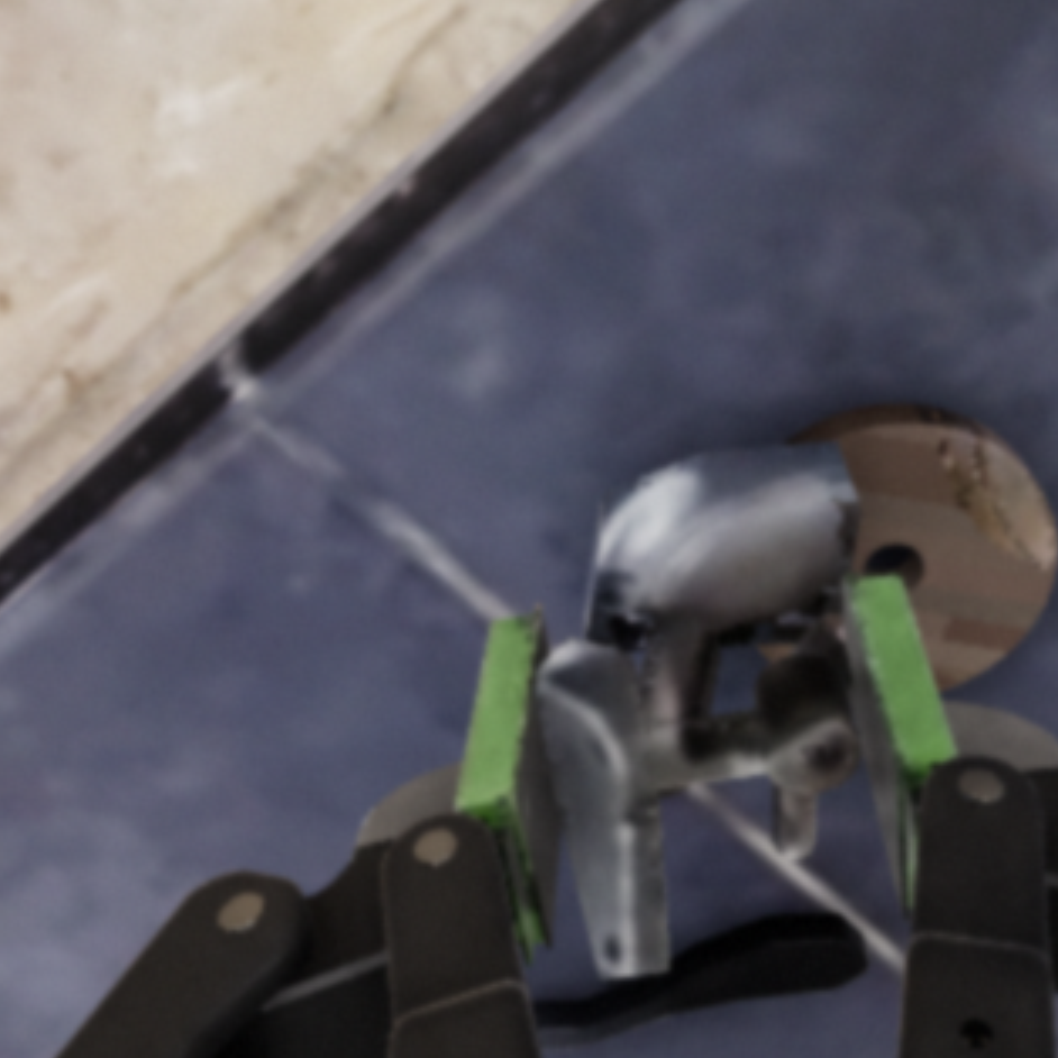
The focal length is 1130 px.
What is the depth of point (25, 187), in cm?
38.0
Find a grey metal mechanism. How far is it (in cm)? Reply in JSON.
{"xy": [756, 581], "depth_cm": 17.8}
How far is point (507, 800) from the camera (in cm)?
12.5
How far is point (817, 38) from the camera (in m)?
0.19
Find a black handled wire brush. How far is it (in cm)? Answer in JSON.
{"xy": [753, 955], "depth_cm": 26.3}
